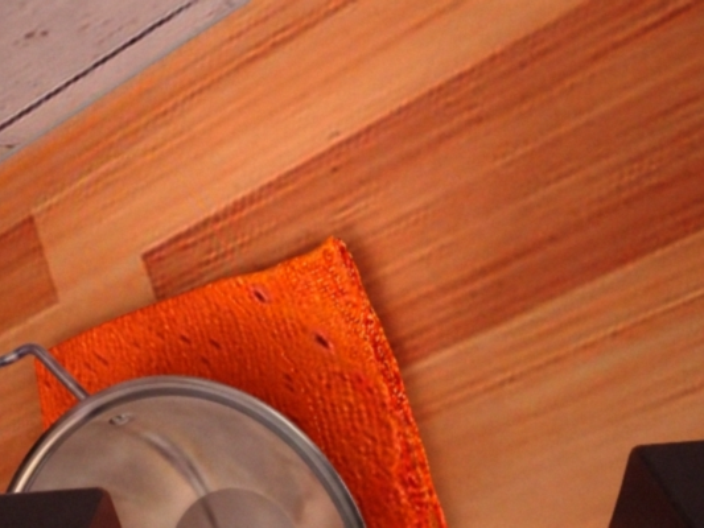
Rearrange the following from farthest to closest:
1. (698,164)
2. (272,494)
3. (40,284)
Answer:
(40,284) > (272,494) > (698,164)

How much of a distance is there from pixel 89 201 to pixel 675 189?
0.16 m

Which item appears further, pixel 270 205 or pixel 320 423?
pixel 270 205

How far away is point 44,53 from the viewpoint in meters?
0.20

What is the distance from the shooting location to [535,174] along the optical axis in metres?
0.18

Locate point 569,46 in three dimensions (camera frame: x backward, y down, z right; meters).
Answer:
(-0.176, -0.051, 0.051)

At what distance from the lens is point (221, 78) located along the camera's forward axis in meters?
0.21

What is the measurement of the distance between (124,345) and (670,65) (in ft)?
0.50

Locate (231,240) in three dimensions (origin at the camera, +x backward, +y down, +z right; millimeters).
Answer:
(-203, -6, -32)

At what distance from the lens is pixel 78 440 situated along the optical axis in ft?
0.58

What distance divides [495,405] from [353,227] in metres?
0.06

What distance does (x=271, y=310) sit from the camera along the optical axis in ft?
0.62

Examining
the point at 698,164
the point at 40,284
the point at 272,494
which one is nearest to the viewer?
the point at 698,164

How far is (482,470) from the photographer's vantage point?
174 mm

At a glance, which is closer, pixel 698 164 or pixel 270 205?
pixel 698 164

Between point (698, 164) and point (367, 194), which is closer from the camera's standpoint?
point (698, 164)

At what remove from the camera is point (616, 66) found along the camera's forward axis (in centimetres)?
17.2

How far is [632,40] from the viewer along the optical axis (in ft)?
0.56

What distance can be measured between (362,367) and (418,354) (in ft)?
0.05

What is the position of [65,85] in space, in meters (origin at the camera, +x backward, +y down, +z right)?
(-0.211, -0.050, -0.079)

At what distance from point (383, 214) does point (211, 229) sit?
49 millimetres

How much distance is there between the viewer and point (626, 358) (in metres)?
0.17

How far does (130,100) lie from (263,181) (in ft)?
0.17
